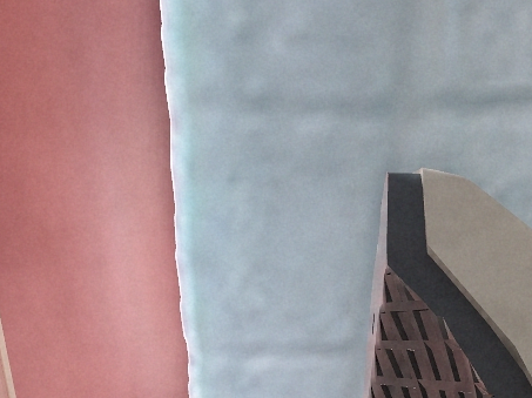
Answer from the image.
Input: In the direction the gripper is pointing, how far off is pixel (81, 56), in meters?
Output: 0.018 meters
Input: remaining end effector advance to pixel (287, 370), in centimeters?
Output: 1.4 centimeters
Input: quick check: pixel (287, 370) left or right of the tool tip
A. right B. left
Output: A
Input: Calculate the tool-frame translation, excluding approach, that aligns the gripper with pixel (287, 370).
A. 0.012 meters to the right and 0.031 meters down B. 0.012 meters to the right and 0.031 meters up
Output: A
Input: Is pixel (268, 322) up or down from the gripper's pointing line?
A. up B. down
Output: B
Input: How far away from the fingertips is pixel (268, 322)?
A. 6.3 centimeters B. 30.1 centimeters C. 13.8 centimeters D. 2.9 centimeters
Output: D
